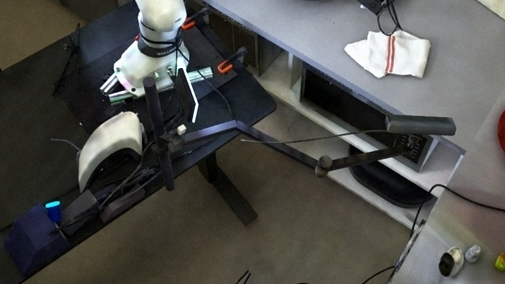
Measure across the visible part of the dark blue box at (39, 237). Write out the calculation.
Physical span ≈ 13.8 cm
Edge pixels: (24, 213), (52, 257)
Span in the image = √((52 − 24)² + (257 − 213)²) = 52 px
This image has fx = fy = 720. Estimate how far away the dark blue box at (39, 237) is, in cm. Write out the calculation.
Distance from the camera = focal length × physical span / span in the image = 720 × 13.8 / 52 = 191.1 cm
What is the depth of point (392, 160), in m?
2.612
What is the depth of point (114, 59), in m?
2.205
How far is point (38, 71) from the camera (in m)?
2.171
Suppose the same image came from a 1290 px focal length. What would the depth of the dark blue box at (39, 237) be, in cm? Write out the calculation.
Distance from the camera = focal length × physical span / span in the image = 1290 × 13.8 / 52 = 342.3 cm
